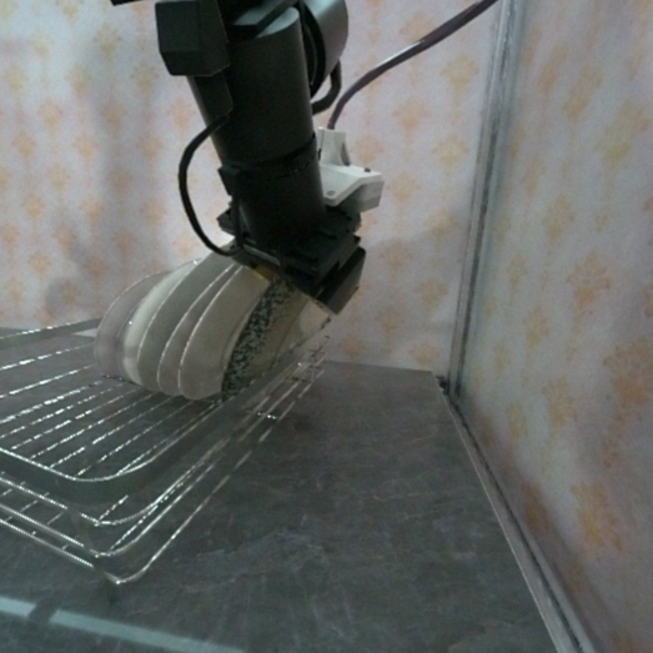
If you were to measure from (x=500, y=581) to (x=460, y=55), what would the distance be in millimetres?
681

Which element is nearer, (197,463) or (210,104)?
(210,104)

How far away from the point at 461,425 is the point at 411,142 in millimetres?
495

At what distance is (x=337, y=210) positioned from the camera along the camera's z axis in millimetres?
213

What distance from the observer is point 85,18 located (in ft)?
1.78

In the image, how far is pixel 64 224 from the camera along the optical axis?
26.00 inches

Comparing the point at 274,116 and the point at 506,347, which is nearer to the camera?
the point at 274,116

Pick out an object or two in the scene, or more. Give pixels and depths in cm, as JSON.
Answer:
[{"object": "metal wire dish rack", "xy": [84, 490], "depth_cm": 16.3}]

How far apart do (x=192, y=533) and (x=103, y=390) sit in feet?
1.07

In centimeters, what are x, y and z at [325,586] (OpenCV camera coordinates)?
(0.0, 18.1, 23.1)

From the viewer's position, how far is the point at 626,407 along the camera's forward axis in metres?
0.23

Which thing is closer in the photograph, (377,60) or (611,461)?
(611,461)

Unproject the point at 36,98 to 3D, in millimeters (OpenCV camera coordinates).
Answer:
(-582, -466, 598)

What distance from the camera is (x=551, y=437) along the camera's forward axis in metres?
0.32

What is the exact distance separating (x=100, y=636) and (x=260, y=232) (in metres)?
0.26

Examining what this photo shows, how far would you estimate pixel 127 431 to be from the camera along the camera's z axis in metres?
0.39

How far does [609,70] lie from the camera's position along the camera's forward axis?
0.26 m

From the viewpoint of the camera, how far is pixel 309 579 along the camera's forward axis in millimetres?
235
